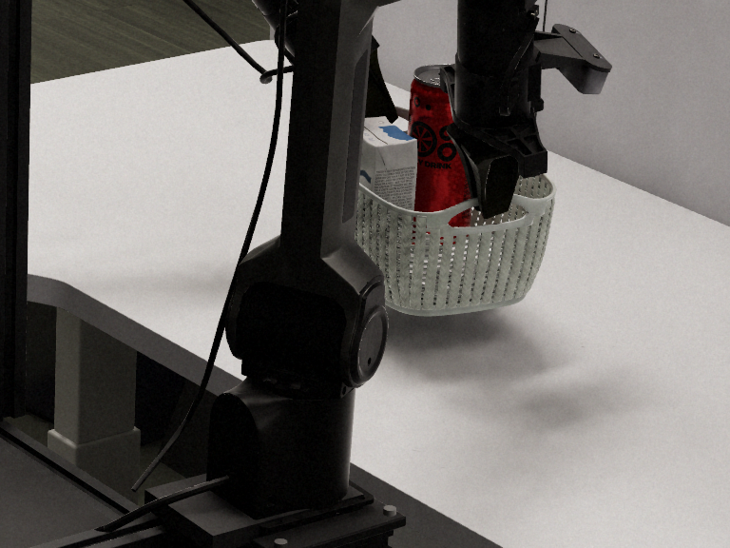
**Tell me the distance from the camera to the green basket seen at (528,240). Answer in feet. No need to be exact.**
8

**In the actual world, the point at (344,304) is how far from the point at (9,160) (feet)? No need to be exact.**
1

**Measure how far the green basket seen at (528,240) and the point at (48,112) are from each other. Answer in feet. No need to be exact.**
2

**Does the point at (288,438) appear closer to the camera than the point at (48,112) in this picture? (yes/no)**
Yes.

**Can you tell how far the point at (344,304) is from the camera (feet)? No need to be exact.**
7

**Which would the camera see as farther away: the point at (158,185) or the point at (9,160)?**
point at (158,185)

